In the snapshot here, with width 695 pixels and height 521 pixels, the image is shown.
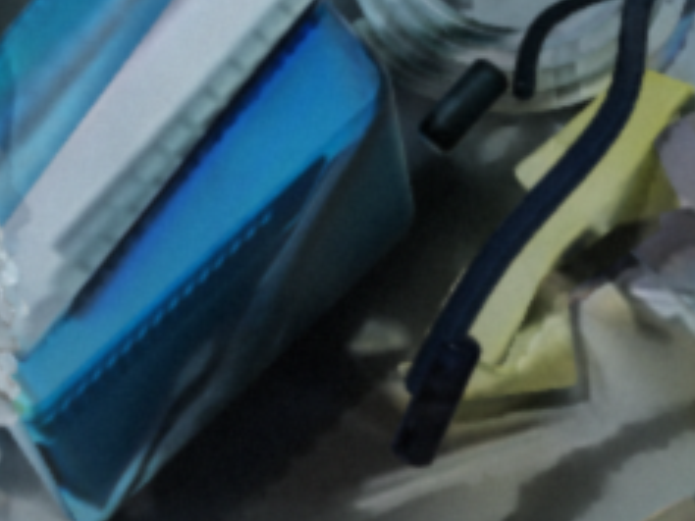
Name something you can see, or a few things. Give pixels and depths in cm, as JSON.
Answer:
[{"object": "black cable", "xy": [431, 419], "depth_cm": 90.7}, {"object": "blue box", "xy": [275, 163], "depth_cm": 91.9}, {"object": "white strip", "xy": [151, 145], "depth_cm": 91.7}]

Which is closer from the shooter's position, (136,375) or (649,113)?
(136,375)

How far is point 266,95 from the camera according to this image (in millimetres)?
926

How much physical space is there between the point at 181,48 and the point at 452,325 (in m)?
0.110

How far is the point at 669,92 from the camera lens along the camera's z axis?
100.9 cm

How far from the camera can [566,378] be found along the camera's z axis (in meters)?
0.976

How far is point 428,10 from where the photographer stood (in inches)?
39.73

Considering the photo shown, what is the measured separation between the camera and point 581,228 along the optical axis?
0.983m

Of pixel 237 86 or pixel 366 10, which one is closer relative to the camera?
pixel 237 86

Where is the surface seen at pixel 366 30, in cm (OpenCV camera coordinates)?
(0.6, -7.0, 102.0)

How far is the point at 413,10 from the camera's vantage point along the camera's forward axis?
1013 mm

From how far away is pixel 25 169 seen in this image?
923mm

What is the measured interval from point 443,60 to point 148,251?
14.1 cm

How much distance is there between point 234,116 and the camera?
92.4 cm

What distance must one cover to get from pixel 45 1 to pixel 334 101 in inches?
3.46

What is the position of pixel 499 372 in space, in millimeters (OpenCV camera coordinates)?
(44, 33, 977)

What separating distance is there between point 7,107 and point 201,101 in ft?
0.182
